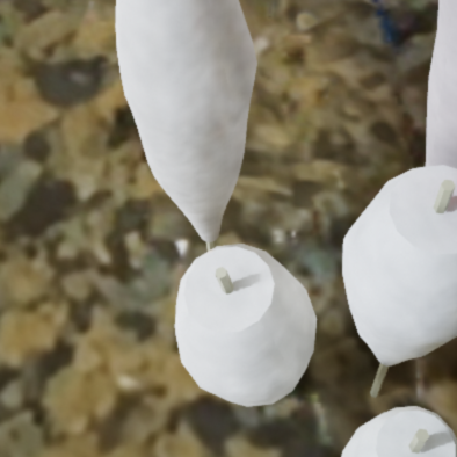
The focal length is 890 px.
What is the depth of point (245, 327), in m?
0.113
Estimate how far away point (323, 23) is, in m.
0.205
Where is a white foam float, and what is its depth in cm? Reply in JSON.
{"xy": [271, 346], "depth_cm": 11.7}
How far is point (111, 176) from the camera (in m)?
0.187
